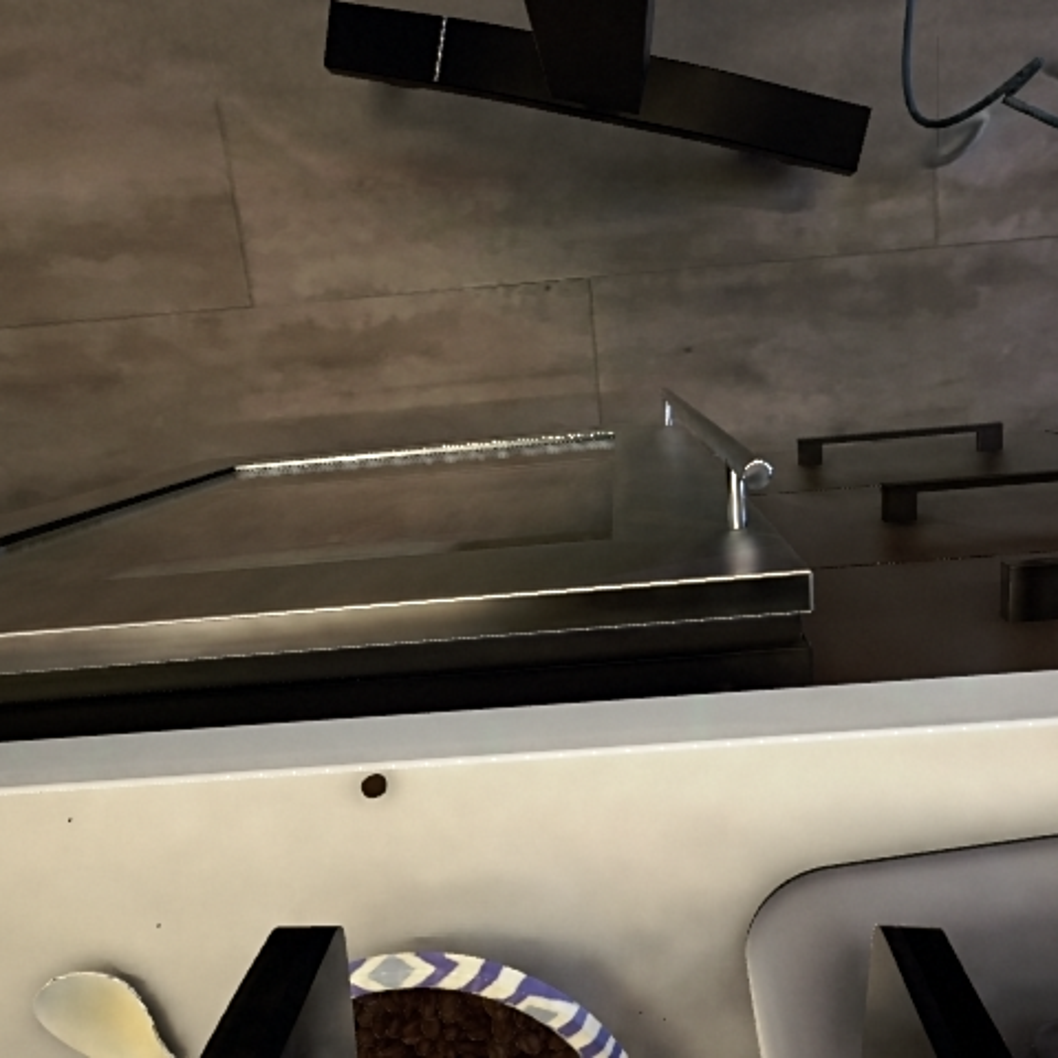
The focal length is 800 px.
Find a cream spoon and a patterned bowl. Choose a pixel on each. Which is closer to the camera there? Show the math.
Cream spoon: pixel (98, 1003), depth ≈ 30.6 cm
Patterned bowl: pixel (439, 964), depth ≈ 26.0 cm
Comparison: 26.0 < 30.6
Answer: patterned bowl
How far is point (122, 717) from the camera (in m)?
0.342
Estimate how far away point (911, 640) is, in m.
0.378
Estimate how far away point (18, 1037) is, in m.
0.313
